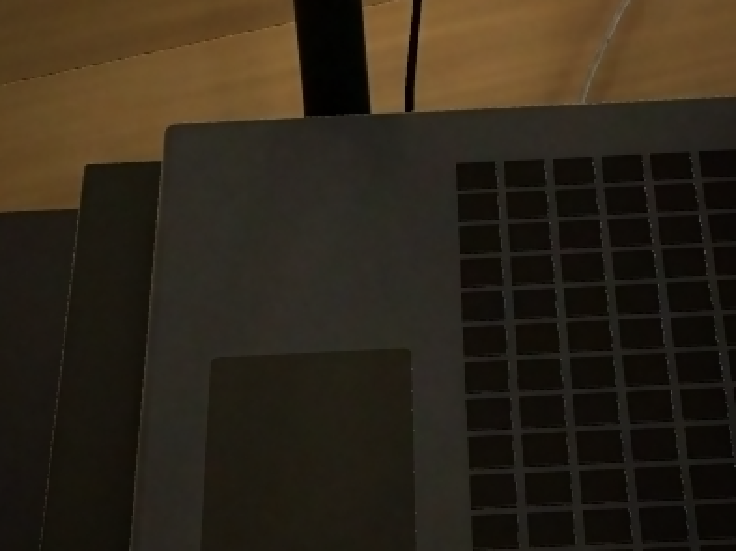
Is the surface at (14, 492) out past 230 cm from the camera? (Y/N) N
The surface at (137, 400) or the surface at (467, 55), farther from camera? It would be the surface at (467, 55).
How far off is the surface at (718, 337) from whoever took this picture? Looks like 101.2 cm.
Let me know the depth of the surface at (150, 391). I'd say 100.9 cm.
Give me the depth of the surface at (53, 398). It's 120.3 cm away.
Calculate the distance from the surface at (14, 492) to the surface at (365, 241). That's roughly 20.4 cm.
Estimate the real-world distance between the surface at (137, 400) and the surface at (718, 337). About 22.0 cm, straight-line.
